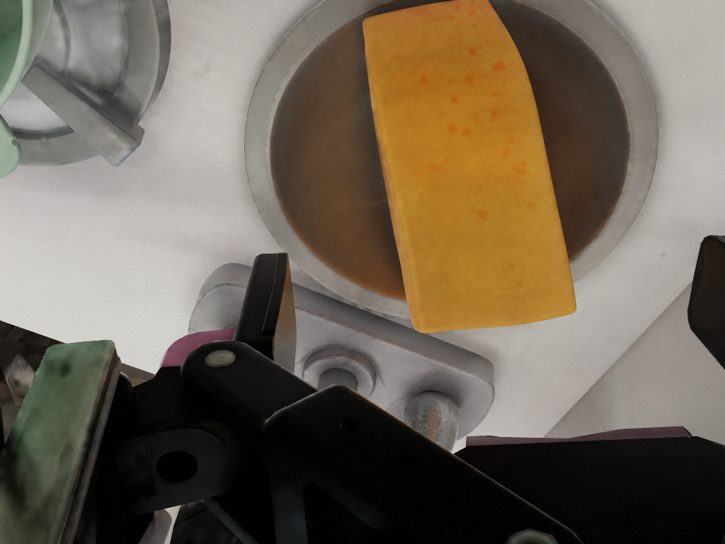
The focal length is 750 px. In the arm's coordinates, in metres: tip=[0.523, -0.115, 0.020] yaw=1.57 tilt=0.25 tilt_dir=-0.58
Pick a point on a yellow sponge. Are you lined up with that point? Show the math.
Yellow sponge: pixel (449, 125)
Where the gripper would land: (476, 80)
Error right in the image ≈ -0.008 m
Error up in the image ≈ -0.011 m
Image right, in the arm's axes = (cos(yaw), sin(yaw)) = (cos(1.57), sin(1.57)) = (0.001, 1.000)
Image up, in the arm's axes = (-sin(yaw), cos(yaw)) = (-1.000, 0.001)
Move = error right × image right + error up × image up = -0.008 × (0.001, 1.000) + (-0.011) × (-1.000, 0.001) = (0.011, -0.008) m
Target = tip + move = (0.523, -0.115) + (0.011, -0.008) = (0.534, -0.123) m
Distance to move = √(0.011² + (-0.008)²) = 0.014 m
Lined up (within 0.02 m)? 0.014 < 0.02, so yes
